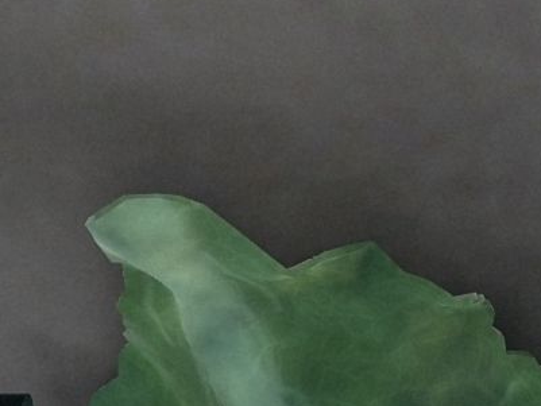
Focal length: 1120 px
(1) The point at 404,389 is how far from the camera (inches)?
Solution: The estimated depth of the point at 404,389 from the camera is 4.7 inches.
(2) I'd like to know which is nearer the camera: the point at 235,81 or the point at 273,279.
Solution: Weighing the point at 235,81 against the point at 273,279 for camera distance, the nearer is the point at 273,279.
(3) Determine whether the point at 61,246 is located at a distance greater than 10 inches from the camera.
Solution: Nope
